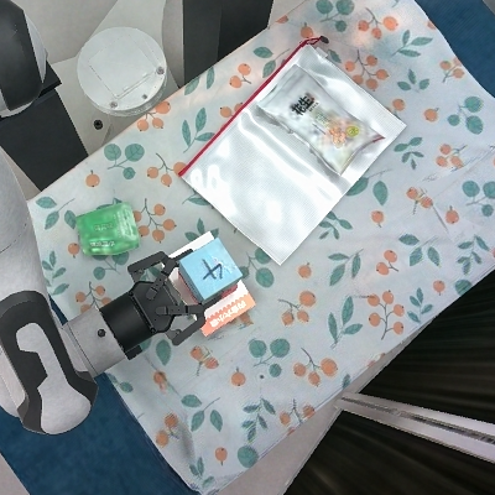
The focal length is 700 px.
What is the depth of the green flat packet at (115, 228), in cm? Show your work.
Real size ≈ 9.7 cm
Edges: (80, 238), (135, 224)
Apparent size = √((135 − 80)² + (238 − 224)²) = 57 px
Distance = focal length × real size ÷ apparent size = 700 × 9.7 ÷ 57 = 119.1 cm
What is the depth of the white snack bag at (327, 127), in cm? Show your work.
Real size ≈ 19.3 cm
Edges: (276, 84), (358, 153)
Apparent size = √((358 − 276)² + (153 − 84)²) = 107 px
Distance = focal length × real size ÷ apparent size = 700 × 19.3 ÷ 107 = 126.3 cm
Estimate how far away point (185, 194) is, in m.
1.230
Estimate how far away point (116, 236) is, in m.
1.204
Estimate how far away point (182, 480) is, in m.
1.155
